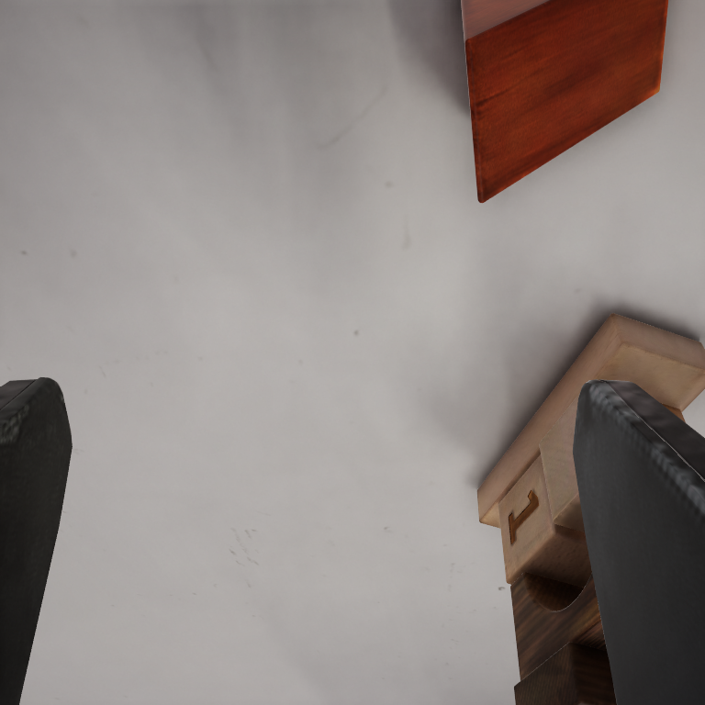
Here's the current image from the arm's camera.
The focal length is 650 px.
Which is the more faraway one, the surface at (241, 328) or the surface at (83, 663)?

The surface at (83, 663)

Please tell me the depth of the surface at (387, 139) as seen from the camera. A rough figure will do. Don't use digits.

Six inches

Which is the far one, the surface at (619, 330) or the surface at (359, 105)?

The surface at (619, 330)

